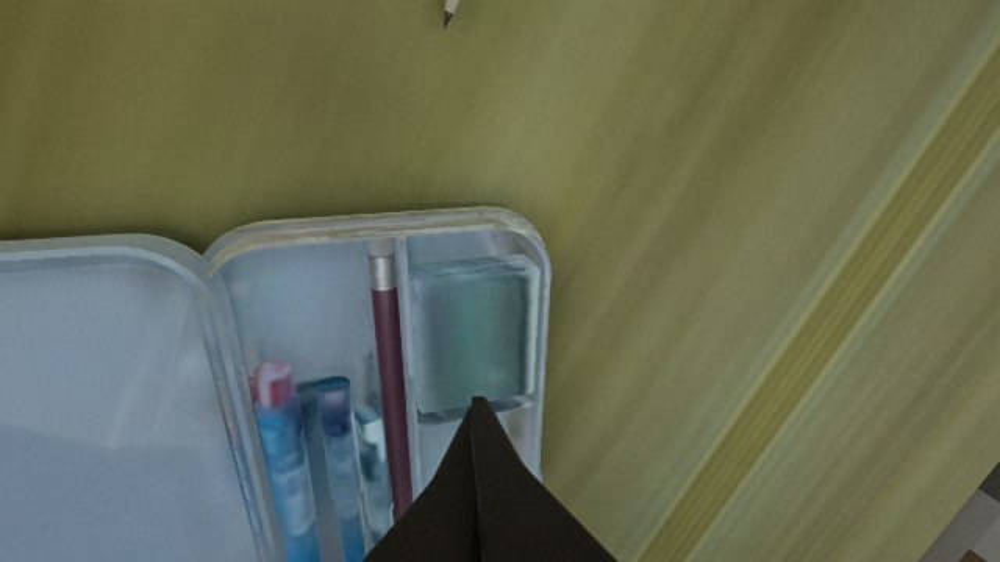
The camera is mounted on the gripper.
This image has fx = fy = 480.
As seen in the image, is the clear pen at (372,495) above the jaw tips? no
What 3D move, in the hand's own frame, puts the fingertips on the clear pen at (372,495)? left 3.5 cm, down 5.4 cm, forward 2.5 cm
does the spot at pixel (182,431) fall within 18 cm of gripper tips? yes
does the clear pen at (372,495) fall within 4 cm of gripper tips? no
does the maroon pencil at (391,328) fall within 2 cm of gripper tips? no
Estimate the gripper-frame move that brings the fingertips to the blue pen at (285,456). left 5.6 cm, down 2.8 cm, forward 1.8 cm
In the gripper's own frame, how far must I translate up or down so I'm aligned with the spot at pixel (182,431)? down 1.6 cm
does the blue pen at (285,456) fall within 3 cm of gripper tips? no
